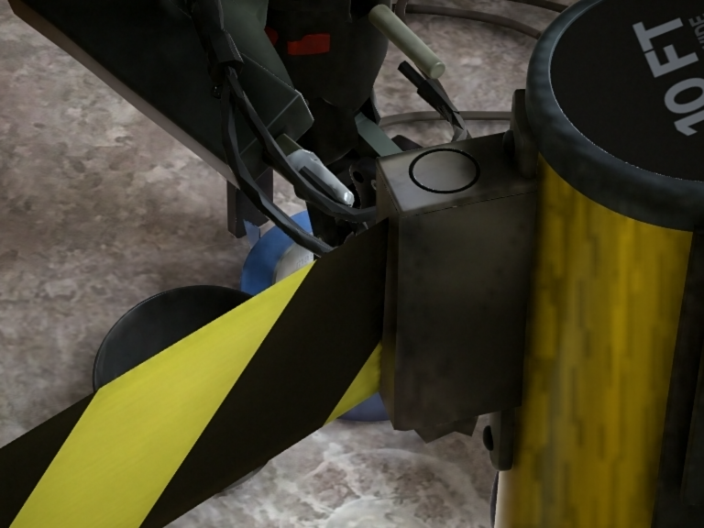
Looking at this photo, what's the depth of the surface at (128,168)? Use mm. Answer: 1113mm
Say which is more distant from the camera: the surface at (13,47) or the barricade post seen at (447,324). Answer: the surface at (13,47)
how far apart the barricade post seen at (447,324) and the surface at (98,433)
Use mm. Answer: 77mm
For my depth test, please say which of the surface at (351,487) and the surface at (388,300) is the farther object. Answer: the surface at (351,487)
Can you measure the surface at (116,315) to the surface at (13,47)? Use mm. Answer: 188mm
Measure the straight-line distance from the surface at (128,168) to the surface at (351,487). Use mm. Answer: 213mm
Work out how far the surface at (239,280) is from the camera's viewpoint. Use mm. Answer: 1065mm
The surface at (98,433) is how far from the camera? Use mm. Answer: 432mm
